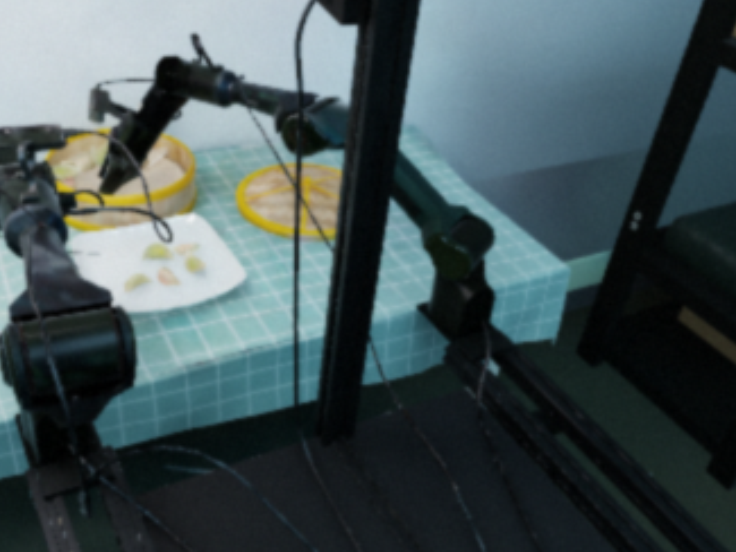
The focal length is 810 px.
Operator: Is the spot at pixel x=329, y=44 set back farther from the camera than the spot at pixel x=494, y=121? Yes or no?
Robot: no
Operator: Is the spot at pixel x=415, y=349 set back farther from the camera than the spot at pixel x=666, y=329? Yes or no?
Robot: no
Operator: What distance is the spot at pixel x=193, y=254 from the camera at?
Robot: 132cm
